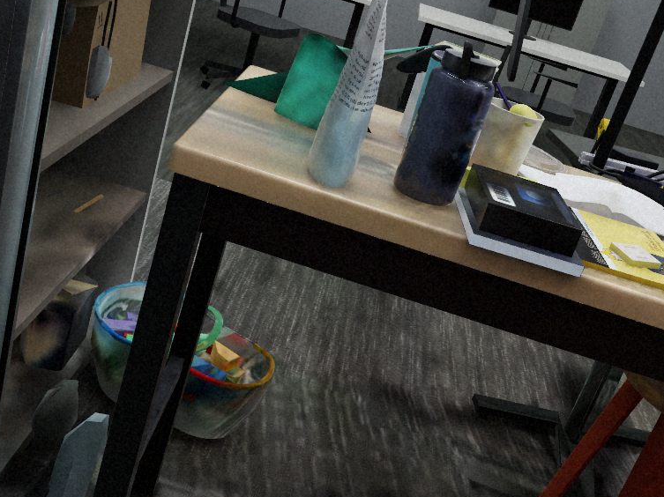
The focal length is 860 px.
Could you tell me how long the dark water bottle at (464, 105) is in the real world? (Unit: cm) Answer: 17.6
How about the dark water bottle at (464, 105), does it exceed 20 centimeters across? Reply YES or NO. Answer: NO
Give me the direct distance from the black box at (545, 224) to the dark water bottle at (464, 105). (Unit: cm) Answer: 18.7
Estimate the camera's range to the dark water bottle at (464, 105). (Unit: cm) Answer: 113.1
